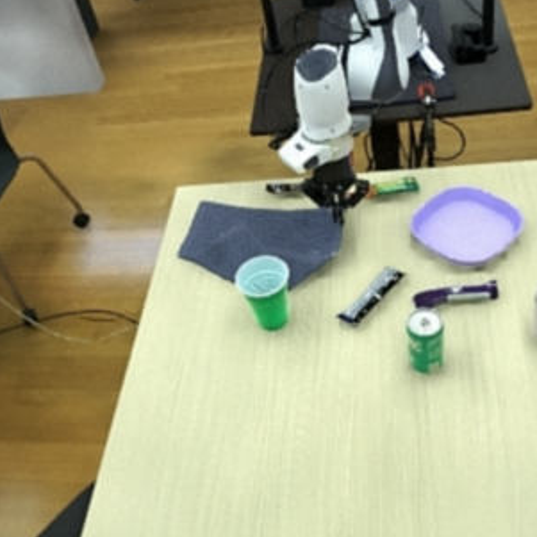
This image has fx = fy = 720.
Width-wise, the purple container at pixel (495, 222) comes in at 0.19 m.
